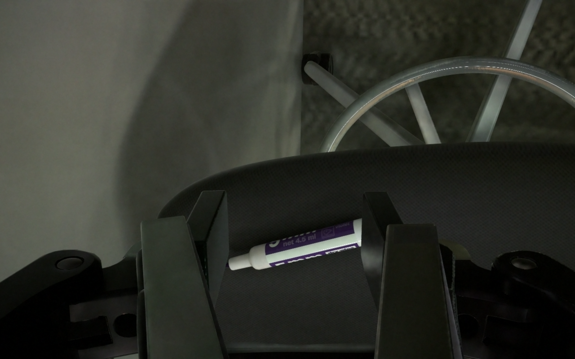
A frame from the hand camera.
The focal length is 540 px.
Operator: what depth is the point at (x=460, y=104) at
Robot: The point at (x=460, y=104) has a depth from the camera of 105.9 cm.
Operator: From the point at (x=313, y=127), how far is the point at (x=452, y=149)?
Robot: Measured in 3D, the distance from the point at (x=313, y=127) to the point at (x=452, y=149) is 79.7 cm.
Operator: does the point at (x=452, y=149) sit further than 18 cm away from the lens
Answer yes or no.
Robot: Yes.
Operator: Of the point at (x=313, y=127) and the point at (x=40, y=115), which sits deeper in the scene?
Robot: Of the point at (x=313, y=127) and the point at (x=40, y=115), the more distant from the viewpoint is the point at (x=313, y=127).
Operator: Range to the point at (x=289, y=194)?
Robot: From the lens, the point at (x=289, y=194) is about 38.2 cm away.
Operator: What's the range from the camera to the point at (x=8, y=10)?
Robot: Along the camera's viewing axis, the point at (x=8, y=10) is 32.9 cm out.
